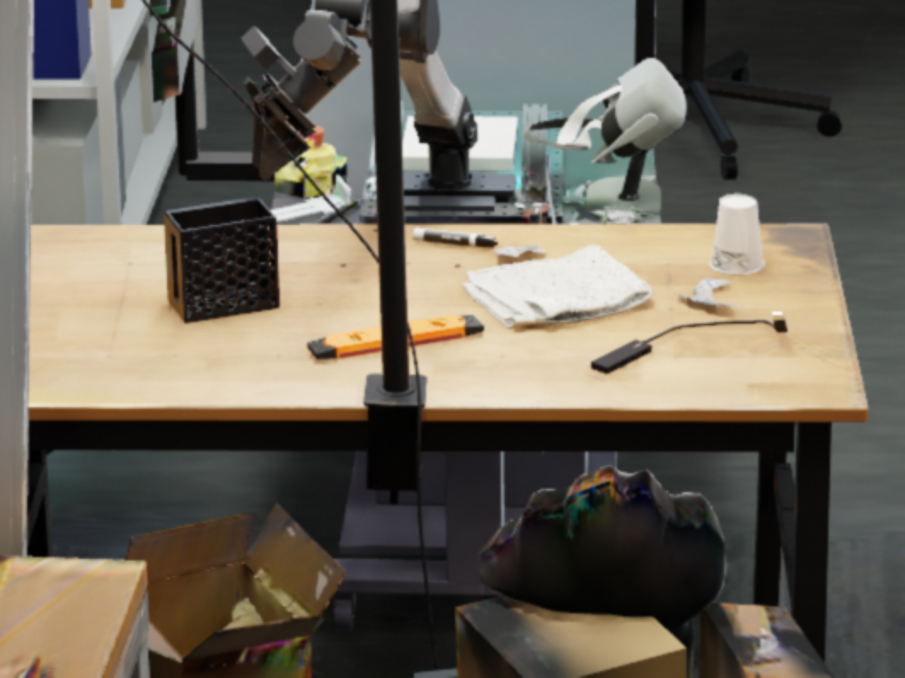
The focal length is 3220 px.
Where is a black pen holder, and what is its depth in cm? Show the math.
Pixel: (208, 244)
Edges: (213, 204), (231, 316)
Span in the image = √((231 − 213)² + (316 − 204)²) = 113 px
Real span ≈ 15.2 cm
Depth = focal length × real span / span in the image = 3220 × 15.2 / 113 = 433.1 cm
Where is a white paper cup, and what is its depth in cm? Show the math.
Pixel: (743, 251)
Edges: (737, 194), (737, 275)
Span in the image = 275 − 194 = 81 px
Real span ≈ 11.2 cm
Depth = focal length × real span / span in the image = 3220 × 11.2 / 81 = 445.2 cm
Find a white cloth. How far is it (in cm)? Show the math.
Pixel: (593, 275)
Edges: (480, 306), (633, 273)
Span in the image = √((633 − 480)² + (306 − 273)²) = 157 px
Real span ≈ 21.7 cm
Depth = focal length × real span / span in the image = 3220 × 21.7 / 157 = 445.1 cm
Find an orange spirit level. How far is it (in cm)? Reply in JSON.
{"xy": [319, 348], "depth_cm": 418.0}
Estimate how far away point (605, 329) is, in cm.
424.9
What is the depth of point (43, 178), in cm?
629.5
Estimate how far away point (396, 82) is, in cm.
392.9
